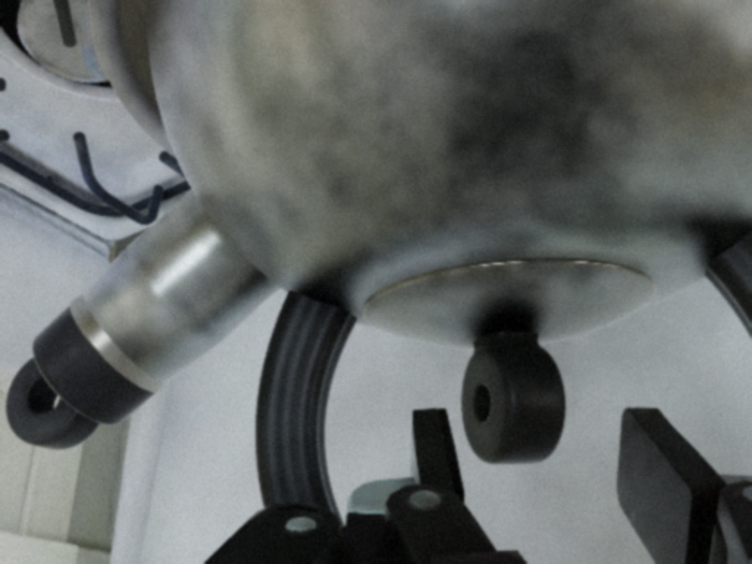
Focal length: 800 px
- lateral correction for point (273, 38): 5.2 cm left
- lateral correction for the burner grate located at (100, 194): 19.3 cm left
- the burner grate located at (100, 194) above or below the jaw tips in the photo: above
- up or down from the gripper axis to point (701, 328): down
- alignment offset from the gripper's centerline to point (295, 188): 4.9 cm left, 5.4 cm up
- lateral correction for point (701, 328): 13.3 cm right
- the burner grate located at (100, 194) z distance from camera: 47.3 cm
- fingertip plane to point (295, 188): 1.5 cm
